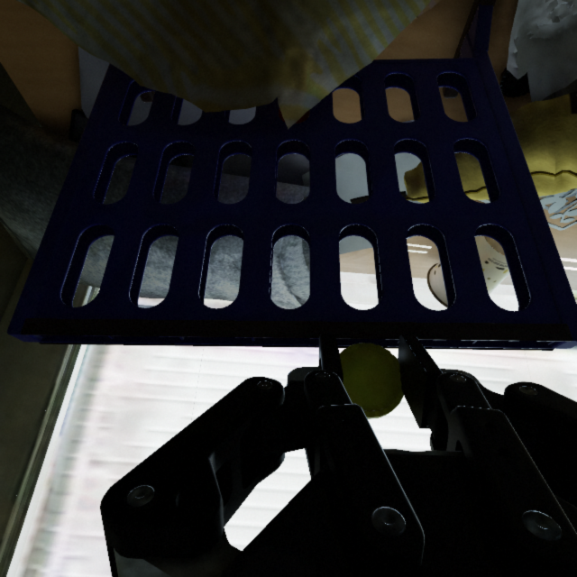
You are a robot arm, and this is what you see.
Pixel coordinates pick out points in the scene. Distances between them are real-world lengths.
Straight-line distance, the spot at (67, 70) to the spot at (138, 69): 148 mm.
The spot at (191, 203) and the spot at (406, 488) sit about 172 mm from each other.
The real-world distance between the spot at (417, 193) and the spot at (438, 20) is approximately 129 mm.
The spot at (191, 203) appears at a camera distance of 204 mm.
